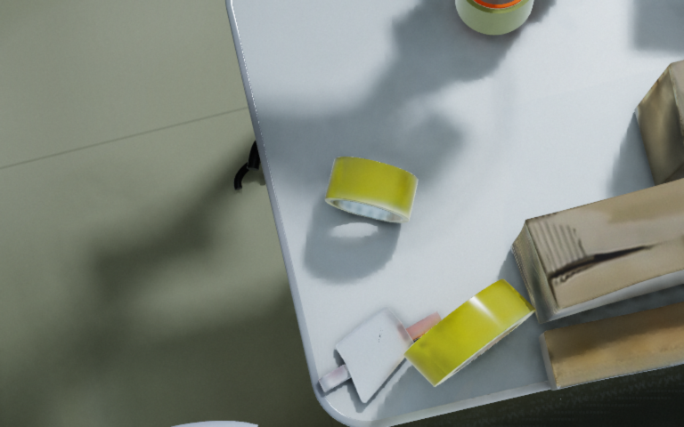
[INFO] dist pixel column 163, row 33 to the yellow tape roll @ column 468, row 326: 1237 millimetres.
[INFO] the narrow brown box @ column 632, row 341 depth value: 990 millimetres.
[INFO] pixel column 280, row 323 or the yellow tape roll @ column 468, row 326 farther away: Pixel column 280, row 323.
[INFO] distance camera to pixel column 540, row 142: 1117 millimetres.
